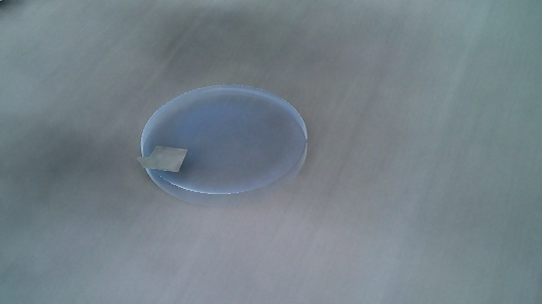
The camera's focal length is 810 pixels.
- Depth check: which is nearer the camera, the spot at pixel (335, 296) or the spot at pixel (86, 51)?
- The spot at pixel (335, 296).
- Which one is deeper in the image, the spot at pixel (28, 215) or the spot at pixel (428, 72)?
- The spot at pixel (428, 72).
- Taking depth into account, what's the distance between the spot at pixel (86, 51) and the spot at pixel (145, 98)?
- 0.069 m.
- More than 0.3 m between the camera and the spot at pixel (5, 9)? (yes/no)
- Yes.
